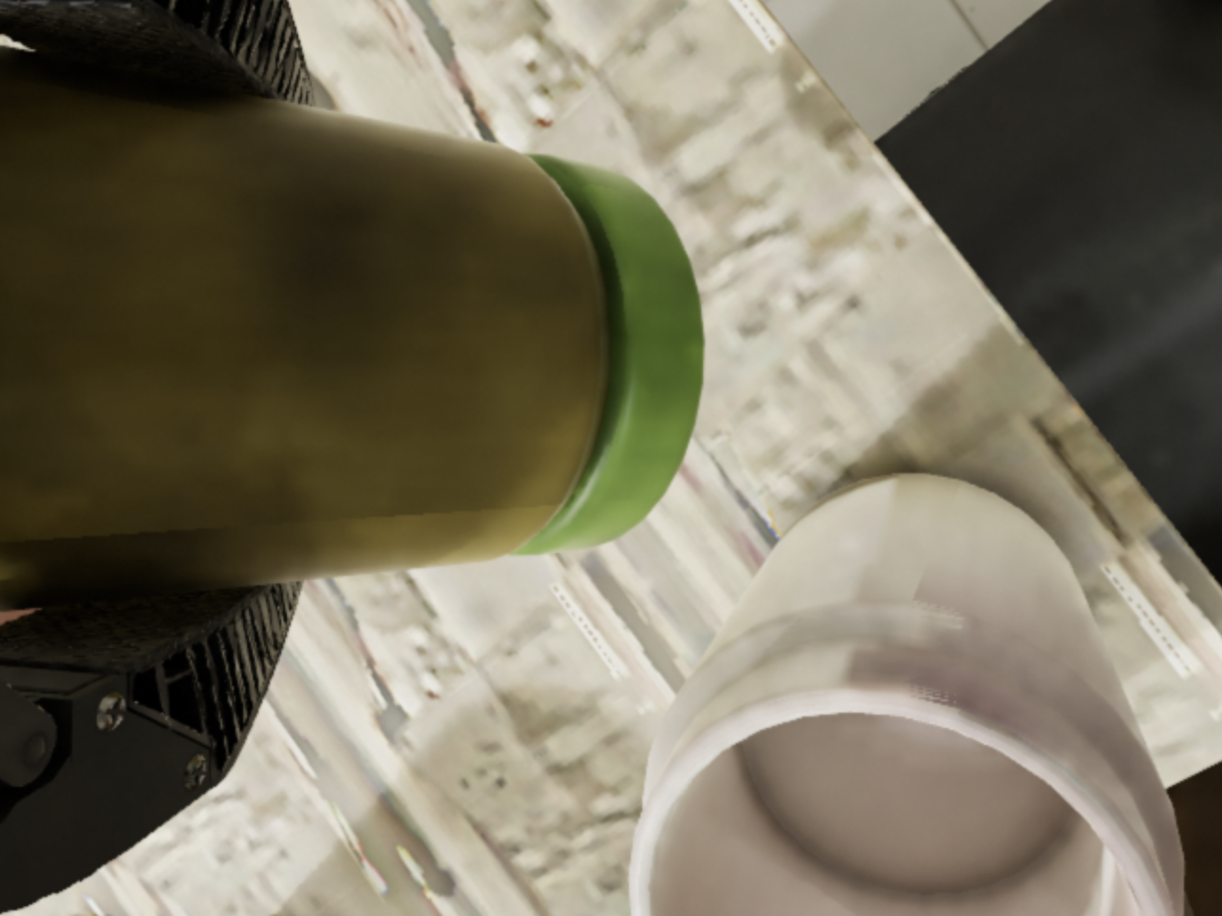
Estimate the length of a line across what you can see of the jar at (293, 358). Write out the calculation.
Real size ~ 7.4 cm
Edge pixels: (293, 102), (293, 581)
Apparent size = 581 - 102 = 479 px
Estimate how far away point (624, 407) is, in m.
0.169
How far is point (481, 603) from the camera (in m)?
0.354
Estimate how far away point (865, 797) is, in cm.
24.1
